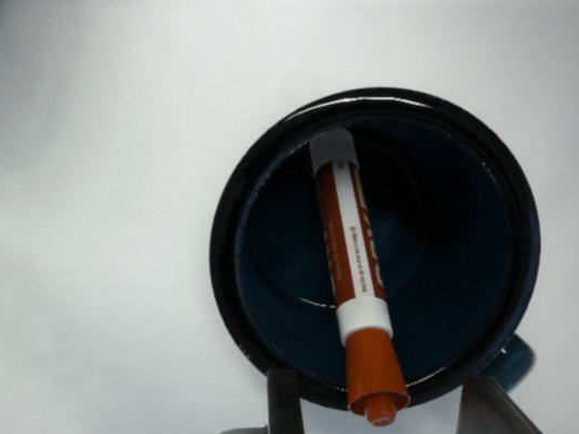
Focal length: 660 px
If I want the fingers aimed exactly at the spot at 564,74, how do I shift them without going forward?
104 mm right / 89 mm up
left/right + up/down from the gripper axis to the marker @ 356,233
6 mm right / 33 mm up
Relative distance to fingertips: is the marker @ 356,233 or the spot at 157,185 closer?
the marker @ 356,233
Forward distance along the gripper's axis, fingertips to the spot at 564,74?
138 mm
